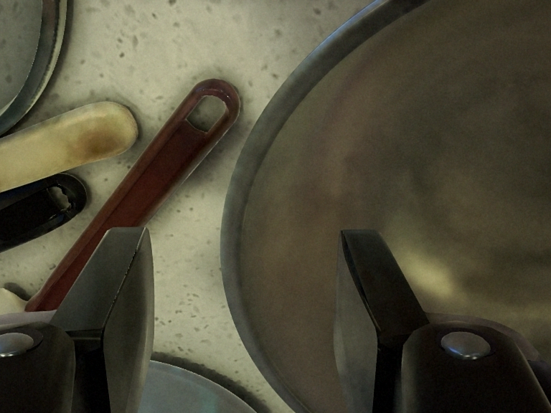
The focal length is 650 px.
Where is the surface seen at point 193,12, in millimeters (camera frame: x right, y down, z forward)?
(-29, -69, 231)

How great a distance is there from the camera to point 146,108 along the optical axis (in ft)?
0.839

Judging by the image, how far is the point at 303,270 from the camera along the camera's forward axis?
235 millimetres

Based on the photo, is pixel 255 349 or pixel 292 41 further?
pixel 292 41

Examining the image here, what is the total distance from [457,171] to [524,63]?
46mm

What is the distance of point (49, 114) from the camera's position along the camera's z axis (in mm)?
265

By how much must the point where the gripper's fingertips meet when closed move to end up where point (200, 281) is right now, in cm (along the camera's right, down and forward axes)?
(-2.9, 2.2, 19.2)

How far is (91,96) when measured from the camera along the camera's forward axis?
0.842ft

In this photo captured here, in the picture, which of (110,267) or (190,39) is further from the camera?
(190,39)

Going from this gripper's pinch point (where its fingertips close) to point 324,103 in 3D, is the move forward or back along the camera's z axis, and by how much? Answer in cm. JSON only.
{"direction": "forward", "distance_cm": 9.3}

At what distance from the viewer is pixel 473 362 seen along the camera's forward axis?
62 millimetres

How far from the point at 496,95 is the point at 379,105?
4.0 cm

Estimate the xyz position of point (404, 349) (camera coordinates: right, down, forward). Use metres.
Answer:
(0.013, 0.014, 0.066)

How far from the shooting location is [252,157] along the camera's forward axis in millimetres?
170

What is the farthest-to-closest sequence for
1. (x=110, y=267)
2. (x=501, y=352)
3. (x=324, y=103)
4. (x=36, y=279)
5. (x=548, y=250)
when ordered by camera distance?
(x=36, y=279) > (x=548, y=250) > (x=324, y=103) > (x=110, y=267) > (x=501, y=352)

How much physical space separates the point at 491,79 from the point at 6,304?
0.805 ft

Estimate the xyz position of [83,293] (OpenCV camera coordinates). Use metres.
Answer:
(-0.024, 0.011, 0.080)

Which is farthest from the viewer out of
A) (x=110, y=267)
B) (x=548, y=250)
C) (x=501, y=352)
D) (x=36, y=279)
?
(x=36, y=279)

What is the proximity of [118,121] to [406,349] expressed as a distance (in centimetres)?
20.1

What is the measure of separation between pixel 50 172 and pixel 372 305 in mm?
212

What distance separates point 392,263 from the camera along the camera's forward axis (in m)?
0.092

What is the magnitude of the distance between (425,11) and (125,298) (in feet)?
0.477

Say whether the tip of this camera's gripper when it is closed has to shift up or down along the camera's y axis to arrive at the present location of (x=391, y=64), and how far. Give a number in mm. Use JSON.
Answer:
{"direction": "up", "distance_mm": 59}

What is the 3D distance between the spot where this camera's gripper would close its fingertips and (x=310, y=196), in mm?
125

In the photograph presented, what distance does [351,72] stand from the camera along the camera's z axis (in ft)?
0.661

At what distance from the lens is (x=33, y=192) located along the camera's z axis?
275mm

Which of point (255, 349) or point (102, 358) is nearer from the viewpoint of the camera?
point (102, 358)
